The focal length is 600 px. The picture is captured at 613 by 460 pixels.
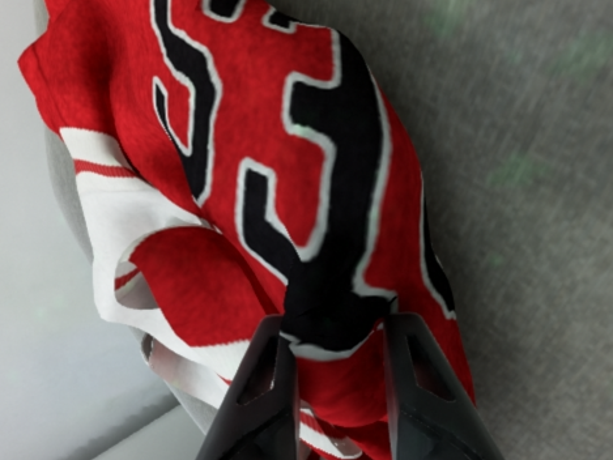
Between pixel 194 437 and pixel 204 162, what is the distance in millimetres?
861

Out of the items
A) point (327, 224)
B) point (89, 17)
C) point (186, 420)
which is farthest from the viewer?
point (186, 420)

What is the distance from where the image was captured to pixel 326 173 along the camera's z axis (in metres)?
0.10

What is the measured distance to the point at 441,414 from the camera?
0.252 ft

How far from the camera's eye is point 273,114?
4.37 inches

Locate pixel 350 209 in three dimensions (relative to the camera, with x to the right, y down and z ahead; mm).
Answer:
(8, -3, 102)

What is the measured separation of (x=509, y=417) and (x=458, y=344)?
0.05m

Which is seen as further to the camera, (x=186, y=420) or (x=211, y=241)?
(x=186, y=420)

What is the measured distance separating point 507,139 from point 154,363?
0.17m

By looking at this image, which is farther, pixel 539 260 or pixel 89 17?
pixel 89 17

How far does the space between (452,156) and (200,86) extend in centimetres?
5.7

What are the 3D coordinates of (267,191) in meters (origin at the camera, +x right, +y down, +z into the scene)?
(-0.007, -0.007, 0.107)

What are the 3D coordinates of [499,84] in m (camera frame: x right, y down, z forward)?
(0.039, -0.030, 0.120)

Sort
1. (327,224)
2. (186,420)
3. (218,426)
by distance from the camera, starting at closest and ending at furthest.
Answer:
(218,426) → (327,224) → (186,420)

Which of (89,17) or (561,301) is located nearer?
(561,301)

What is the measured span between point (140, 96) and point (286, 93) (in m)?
0.05

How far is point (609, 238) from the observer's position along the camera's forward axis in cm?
11.8

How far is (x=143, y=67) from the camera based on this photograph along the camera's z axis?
14.3cm

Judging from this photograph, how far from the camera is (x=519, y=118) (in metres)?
0.12

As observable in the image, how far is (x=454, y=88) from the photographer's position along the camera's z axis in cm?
12.8

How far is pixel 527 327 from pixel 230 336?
2.71 inches

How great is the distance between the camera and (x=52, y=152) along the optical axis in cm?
35.0

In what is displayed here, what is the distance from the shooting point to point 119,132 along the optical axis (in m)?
0.17
